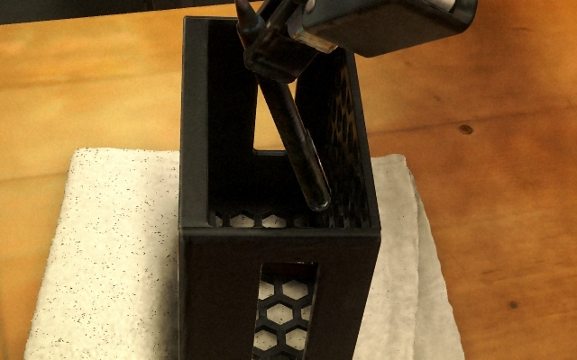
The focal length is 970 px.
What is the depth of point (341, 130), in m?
0.452
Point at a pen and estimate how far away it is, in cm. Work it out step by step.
Position in the image: (275, 91)
Endpoints: (283, 143), (309, 133)
Span in the image = √((309 − 283)² + (143 − 133)²) = 28 px
True span ≈ 1.2 cm
Depth = focal length × true span / span in the image = 970 × 1.2 / 28 = 41.6 cm
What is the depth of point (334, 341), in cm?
42.5
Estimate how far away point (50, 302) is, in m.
0.488
